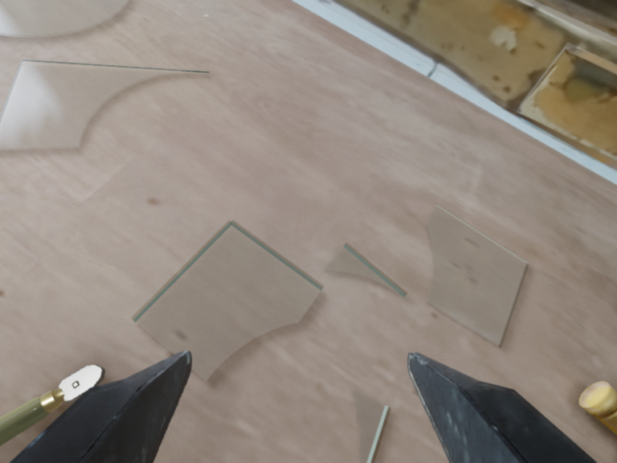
how about the surface at 528,403, is it farther than 3.8 cm from the camera yes
the depth at the small clear glass triangle near 352,261 (centimeters)? Round it. Digits only. 32
Need depth of the green glass cutter near 4,432 from the camera. (in centimeters) Round it. Digits only. 20
How much distance separates the camera from the surface at 488,456 (centimeters)? Round it. Digits only. 7
